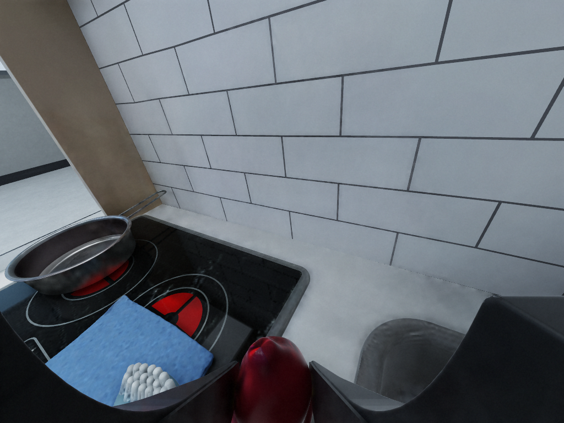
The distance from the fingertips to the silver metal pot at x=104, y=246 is 10.1 inches.
